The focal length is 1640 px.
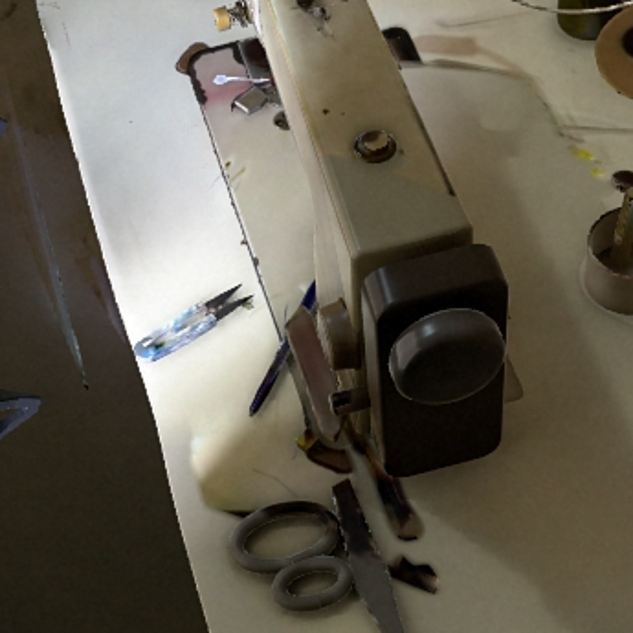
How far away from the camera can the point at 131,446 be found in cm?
225.8

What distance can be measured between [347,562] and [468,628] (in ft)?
0.347

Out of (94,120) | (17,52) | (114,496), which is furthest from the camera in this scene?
(17,52)

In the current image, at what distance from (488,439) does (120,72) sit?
0.552 metres

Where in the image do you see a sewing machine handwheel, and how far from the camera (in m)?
[443, 371], 1.115 m

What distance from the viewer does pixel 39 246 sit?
2.490 meters

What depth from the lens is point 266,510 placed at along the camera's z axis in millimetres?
1256

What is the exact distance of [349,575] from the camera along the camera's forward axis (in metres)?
1.218

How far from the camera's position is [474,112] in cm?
151.6

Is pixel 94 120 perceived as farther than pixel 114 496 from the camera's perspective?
No

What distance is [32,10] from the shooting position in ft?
9.233

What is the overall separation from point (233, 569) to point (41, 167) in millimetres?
1462

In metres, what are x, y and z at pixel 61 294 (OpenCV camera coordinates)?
(-0.377, -0.032, 2.431)

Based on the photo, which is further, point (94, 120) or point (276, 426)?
point (94, 120)

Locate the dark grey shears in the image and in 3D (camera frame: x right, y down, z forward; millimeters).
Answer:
(375, 600), at (43, 210, 1208)

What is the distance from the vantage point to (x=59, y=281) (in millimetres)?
2446

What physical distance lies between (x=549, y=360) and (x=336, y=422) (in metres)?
0.206

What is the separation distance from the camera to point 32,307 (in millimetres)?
2419

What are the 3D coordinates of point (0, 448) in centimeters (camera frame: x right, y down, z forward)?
(-43.7, 18.3, 226.9)
